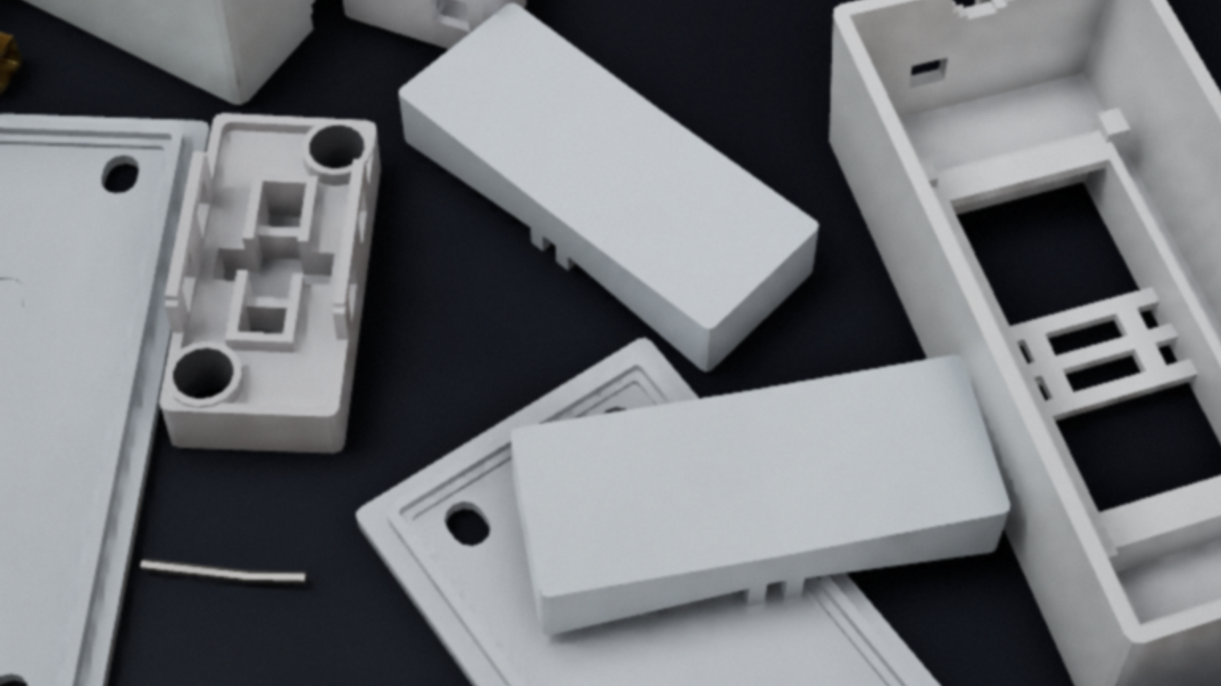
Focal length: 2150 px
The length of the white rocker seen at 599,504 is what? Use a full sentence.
Lengthwise, the white rocker seen at 599,504 comes in at around 4.7 centimetres.
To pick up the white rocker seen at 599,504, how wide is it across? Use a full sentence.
Edge to edge, the white rocker seen at 599,504 spans 1.9 centimetres.
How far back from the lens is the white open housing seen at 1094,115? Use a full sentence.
The picture puts the white open housing seen at 1094,115 at a depth of 25.3 centimetres.
